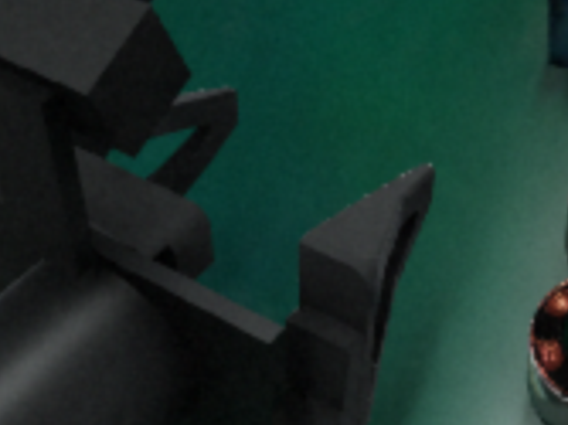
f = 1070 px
Prompt: I need to know: is the point at x=290, y=236 nearer the camera than the point at x=42, y=192 is?
Response: no

Prompt: Guess how far the point at x=562, y=107 is from the lens. Answer in mm. Answer in a sentence.
Response: The camera is separated from the point at x=562, y=107 by 437 millimeters.

Prompt: Give an estimate of the distance between the point at x=236, y=355 and the point at x=562, y=107. Answer in mm. Answer in a sentence.
Response: The point at x=236, y=355 and the point at x=562, y=107 sit about 238 millimeters from each other.

Prompt: Is the gap between the camera and the point at x=107, y=219 smaller than 400 millimeters?
Response: yes

Prompt: Guess how far the point at x=219, y=76 is from the lens. Answer in mm. Tell me briefly.
Response: The depth of the point at x=219, y=76 is 478 millimeters.

Prompt: Estimate the distance between the camera and the point at x=413, y=86. Answer in mm. Answer in a sentence.
Response: The z-distance from the camera to the point at x=413, y=86 is 457 millimeters.

Prompt: What is the distance between the camera and the point at x=236, y=355 in mm? Answer in a sentence.
Response: Looking through the camera, the point at x=236, y=355 is about 250 millimeters away.

